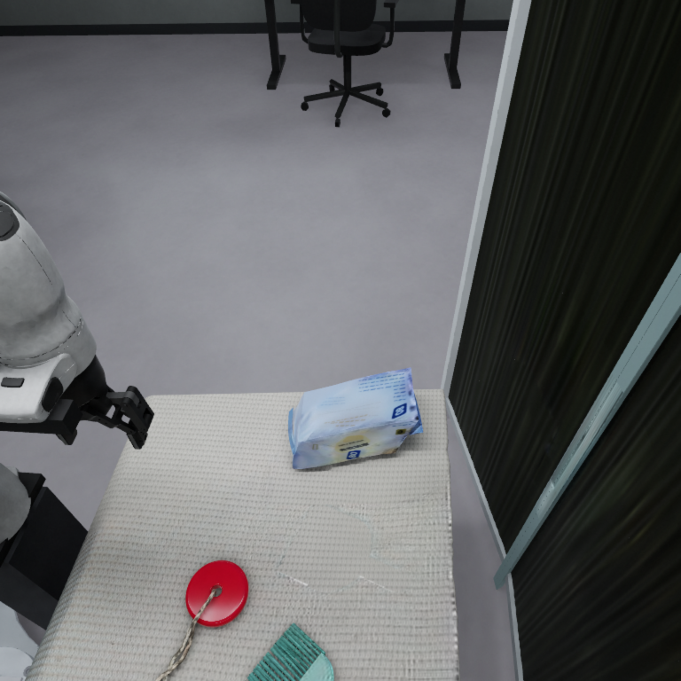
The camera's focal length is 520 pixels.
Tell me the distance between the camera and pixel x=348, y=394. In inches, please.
Pixel x=348, y=394 lies at roughly 38.9 inches from the camera.
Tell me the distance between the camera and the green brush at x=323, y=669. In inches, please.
The green brush at x=323, y=669 lies at roughly 29.6 inches from the camera.
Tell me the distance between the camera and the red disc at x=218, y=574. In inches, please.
The red disc at x=218, y=574 lies at roughly 33.1 inches from the camera.
